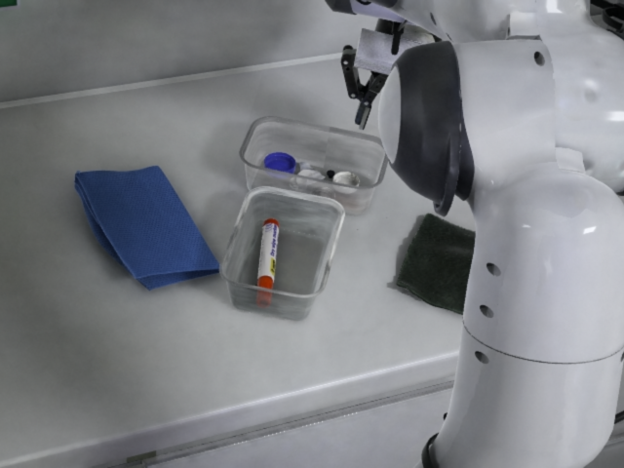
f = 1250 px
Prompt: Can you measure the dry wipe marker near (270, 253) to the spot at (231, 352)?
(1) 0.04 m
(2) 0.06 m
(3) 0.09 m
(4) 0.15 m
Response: (4)

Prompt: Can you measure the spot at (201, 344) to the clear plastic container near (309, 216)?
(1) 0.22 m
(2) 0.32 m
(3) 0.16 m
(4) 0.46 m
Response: (1)

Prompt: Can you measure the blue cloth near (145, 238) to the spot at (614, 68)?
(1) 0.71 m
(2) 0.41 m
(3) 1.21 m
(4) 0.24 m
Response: (1)

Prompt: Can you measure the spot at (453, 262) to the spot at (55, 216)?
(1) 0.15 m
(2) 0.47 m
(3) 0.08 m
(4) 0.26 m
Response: (2)

